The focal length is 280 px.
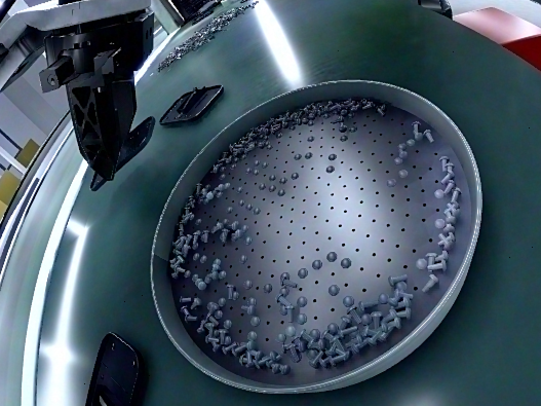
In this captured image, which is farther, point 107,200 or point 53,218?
point 53,218

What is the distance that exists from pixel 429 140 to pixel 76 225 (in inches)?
11.49

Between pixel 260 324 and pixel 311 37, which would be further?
pixel 311 37

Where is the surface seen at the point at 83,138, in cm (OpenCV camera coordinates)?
(-11.0, -3.9, 14.0)

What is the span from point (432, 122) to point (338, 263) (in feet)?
0.194

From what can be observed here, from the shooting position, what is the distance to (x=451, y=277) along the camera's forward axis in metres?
0.058

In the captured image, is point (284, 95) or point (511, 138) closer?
point (511, 138)

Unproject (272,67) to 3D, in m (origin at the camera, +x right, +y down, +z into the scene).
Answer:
(-0.001, -0.102, 0.199)

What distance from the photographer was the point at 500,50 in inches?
4.09

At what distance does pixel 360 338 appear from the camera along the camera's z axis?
0.059 m

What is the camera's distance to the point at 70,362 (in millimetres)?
133

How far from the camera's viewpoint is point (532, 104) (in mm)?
78

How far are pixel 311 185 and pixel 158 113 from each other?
23.7 cm

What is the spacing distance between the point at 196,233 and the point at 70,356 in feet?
0.450

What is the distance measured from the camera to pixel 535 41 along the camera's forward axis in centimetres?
45.0

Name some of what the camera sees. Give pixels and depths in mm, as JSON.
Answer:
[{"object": "black plate", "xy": [127, 372], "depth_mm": 101}]

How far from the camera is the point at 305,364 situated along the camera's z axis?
64 millimetres

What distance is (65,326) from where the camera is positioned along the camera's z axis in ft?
0.515
